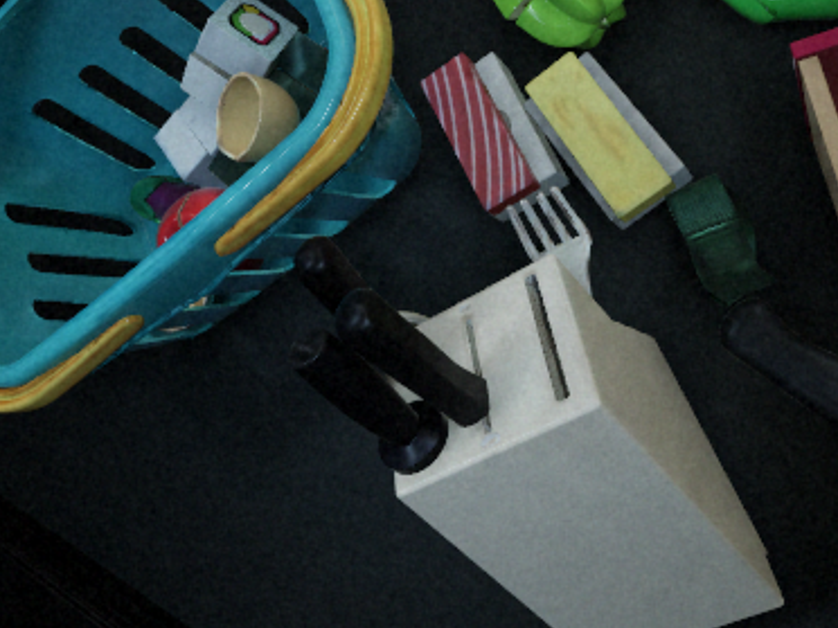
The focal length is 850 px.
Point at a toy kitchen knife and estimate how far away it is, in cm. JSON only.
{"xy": [386, 332], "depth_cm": 23.1}
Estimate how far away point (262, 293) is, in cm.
47.0
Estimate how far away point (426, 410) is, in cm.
26.2
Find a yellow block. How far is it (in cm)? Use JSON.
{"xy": [622, 187], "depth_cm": 34.6}
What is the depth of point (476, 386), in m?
0.252
